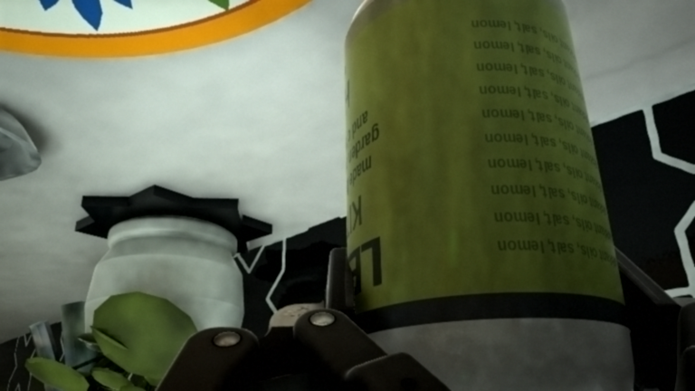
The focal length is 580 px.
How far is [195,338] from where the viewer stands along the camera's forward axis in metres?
0.11

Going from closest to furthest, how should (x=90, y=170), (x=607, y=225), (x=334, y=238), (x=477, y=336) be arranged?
(x=477, y=336), (x=607, y=225), (x=90, y=170), (x=334, y=238)

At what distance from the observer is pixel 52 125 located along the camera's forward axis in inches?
13.33

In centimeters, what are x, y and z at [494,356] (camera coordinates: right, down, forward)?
(2.9, 3.2, 11.4)

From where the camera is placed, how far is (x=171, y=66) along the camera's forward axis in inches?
11.28

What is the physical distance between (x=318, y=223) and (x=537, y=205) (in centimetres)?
38.0

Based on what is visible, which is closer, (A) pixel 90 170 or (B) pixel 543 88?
(B) pixel 543 88

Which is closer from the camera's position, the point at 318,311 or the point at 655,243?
the point at 318,311

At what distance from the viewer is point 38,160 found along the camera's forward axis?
0.34 metres

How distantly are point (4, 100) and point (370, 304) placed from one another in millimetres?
274

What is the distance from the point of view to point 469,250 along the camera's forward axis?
0.12 m

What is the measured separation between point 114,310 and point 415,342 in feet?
0.95

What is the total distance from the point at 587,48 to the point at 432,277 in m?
0.20

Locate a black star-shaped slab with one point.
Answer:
[208, 208]

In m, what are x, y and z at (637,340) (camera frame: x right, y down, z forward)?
(0.067, 0.034, 0.134)

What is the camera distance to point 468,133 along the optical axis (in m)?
0.13

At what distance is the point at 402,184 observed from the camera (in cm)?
13.4

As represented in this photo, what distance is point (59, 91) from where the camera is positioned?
0.31m
